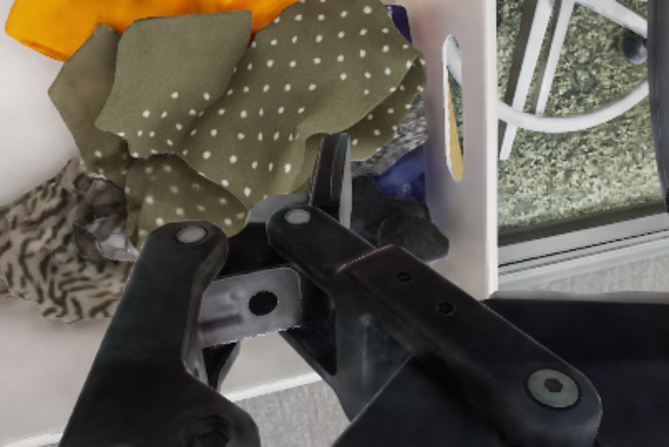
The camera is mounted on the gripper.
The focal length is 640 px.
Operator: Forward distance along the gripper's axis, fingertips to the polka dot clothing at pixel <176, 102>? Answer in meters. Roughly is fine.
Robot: 0.21 meters.
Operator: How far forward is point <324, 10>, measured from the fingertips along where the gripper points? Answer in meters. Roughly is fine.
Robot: 0.24 meters.
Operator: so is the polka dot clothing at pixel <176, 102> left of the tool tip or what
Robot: Yes.
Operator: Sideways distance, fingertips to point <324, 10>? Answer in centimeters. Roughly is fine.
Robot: 7 centimeters left.
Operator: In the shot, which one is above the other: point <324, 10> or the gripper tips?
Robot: Point <324, 10>.
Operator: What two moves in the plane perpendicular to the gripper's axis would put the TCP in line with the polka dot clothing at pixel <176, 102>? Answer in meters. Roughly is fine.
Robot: 0.16 meters left, 0.07 meters down.
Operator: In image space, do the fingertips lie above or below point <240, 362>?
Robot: Above.
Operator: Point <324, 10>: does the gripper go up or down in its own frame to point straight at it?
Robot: Down.
